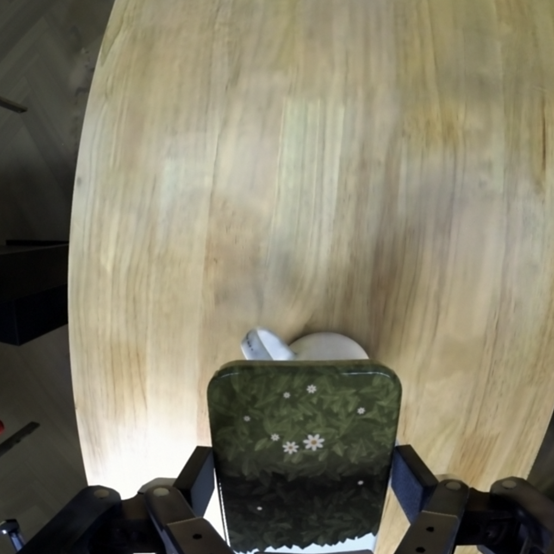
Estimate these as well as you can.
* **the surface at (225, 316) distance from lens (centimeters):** 30
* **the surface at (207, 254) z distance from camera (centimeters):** 29
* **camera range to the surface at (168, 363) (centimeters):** 31
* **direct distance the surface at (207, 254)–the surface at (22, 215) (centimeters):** 110
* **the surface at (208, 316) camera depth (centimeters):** 30
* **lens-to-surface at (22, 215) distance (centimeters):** 100
